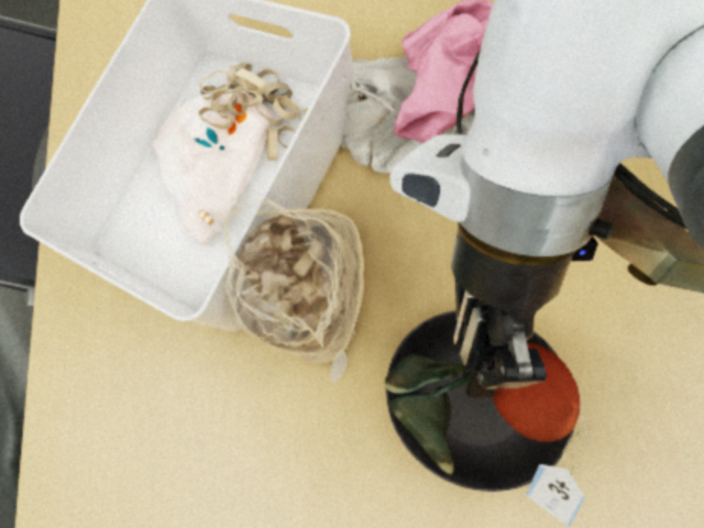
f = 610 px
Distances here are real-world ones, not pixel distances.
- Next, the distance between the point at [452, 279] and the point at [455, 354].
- 8.6cm
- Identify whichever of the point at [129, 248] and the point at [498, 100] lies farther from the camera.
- The point at [129, 248]
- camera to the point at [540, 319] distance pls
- 73.1cm
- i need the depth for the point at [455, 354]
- 72.8cm
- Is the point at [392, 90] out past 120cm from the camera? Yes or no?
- No
